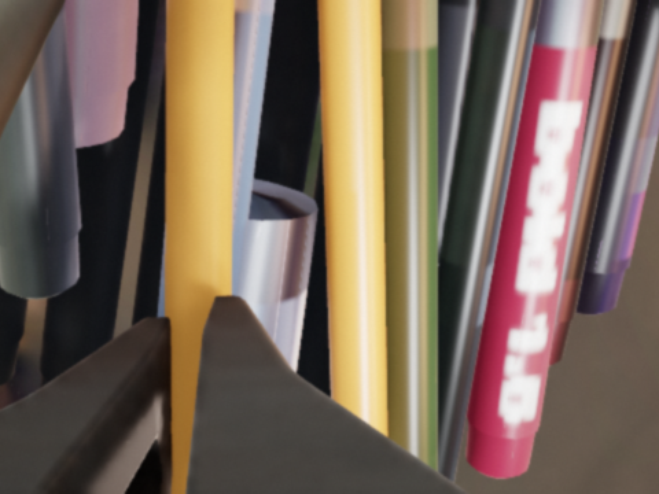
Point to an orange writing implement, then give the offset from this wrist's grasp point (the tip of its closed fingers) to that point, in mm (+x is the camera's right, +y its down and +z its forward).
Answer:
[353, 386], offset (18, 6, 17)

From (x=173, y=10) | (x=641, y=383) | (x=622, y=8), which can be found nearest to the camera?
(x=173, y=10)

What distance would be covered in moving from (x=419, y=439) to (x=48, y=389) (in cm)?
6.8

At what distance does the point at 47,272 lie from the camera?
126 millimetres

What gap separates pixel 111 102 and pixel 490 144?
48 millimetres

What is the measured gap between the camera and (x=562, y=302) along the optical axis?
0.15 m

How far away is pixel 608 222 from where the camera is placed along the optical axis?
5.91 inches

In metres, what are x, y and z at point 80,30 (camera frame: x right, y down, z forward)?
(-0.029, -0.025, 0.121)

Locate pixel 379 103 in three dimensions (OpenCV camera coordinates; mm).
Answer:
(6, -17, 127)

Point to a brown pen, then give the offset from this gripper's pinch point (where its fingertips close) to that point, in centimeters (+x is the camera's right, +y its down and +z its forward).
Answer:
[614,50], offset (5.1, -3.7, 1.8)

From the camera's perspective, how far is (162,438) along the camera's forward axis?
10.9 centimetres

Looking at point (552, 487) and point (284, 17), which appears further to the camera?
point (552, 487)

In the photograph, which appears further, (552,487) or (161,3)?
(552,487)

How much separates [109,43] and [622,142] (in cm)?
7.0

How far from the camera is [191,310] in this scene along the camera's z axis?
0.12 m

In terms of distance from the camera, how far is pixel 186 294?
0.12 metres

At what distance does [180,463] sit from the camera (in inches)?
4.59

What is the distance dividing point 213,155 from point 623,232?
6.7 cm

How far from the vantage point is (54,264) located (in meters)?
0.13
